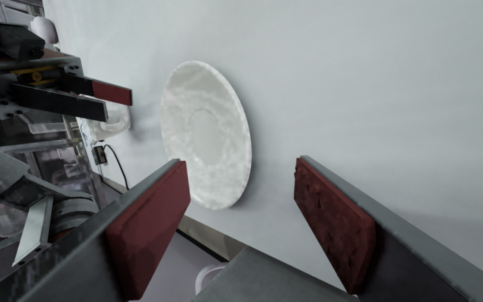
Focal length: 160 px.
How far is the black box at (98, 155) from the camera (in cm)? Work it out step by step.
Real size ≈ 7.9 cm
Opposite edges: (96, 146), (101, 164)
Size in pixels = sqrt((101 - 96)^2 + (164 - 146)^2) = 19 px
Distance from the camera = focal length * real size / size in pixels = 160 * 7.9 / 19 = 66.5 cm
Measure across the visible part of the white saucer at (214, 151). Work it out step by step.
Real size ≈ 14.1 cm
Opposite edges: (187, 61), (224, 209)
Size in pixels = sqrt((224 - 187)^2 + (209 - 61)^2) = 153 px
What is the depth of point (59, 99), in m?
0.160
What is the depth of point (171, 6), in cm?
17.5
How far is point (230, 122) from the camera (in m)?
0.138
